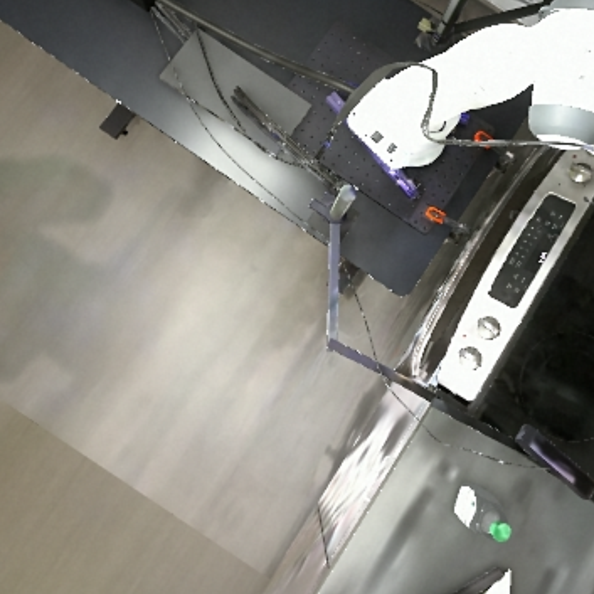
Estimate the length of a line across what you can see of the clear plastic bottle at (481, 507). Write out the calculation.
True size ~ 7.8 cm
Endpoints: (467, 526), (492, 494)
Size in pixels = sqrt((492 - 467)**2 + (526 - 494)**2) = 41 px
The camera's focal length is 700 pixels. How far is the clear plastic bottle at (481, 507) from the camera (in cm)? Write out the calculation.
Depth = focal length * true size / size in pixels = 700 * 7.8 / 41 = 133.2 cm
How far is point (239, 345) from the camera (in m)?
2.377
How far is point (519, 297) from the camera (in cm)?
157.4
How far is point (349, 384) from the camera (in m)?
2.391
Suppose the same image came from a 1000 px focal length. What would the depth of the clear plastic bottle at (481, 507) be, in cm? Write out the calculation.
Depth = focal length * true size / size in pixels = 1000 * 7.8 / 41 = 190.2 cm
